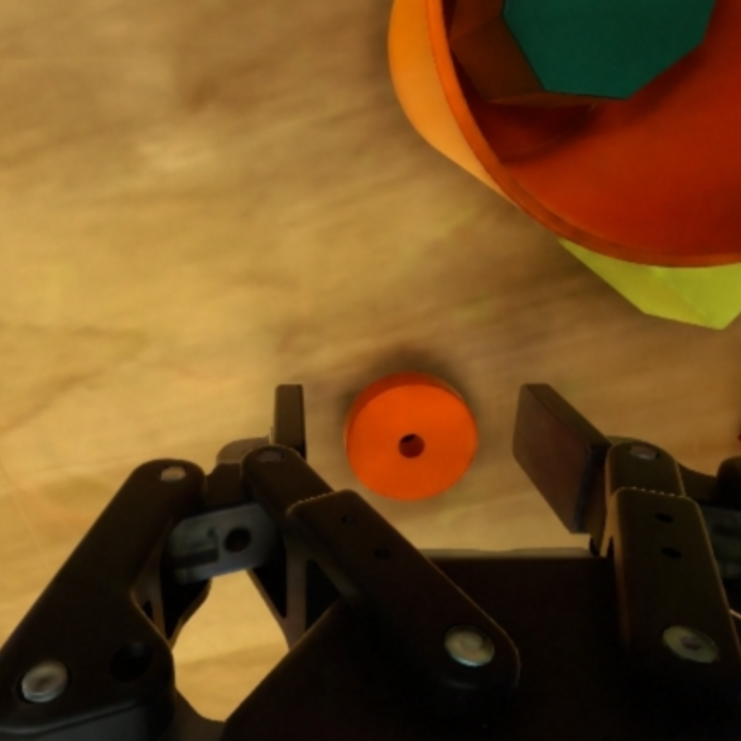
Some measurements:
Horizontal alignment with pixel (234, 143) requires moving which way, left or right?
left
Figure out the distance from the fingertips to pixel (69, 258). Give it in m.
about 0.099 metres
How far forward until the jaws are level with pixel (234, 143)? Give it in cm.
about 1.1 centimetres
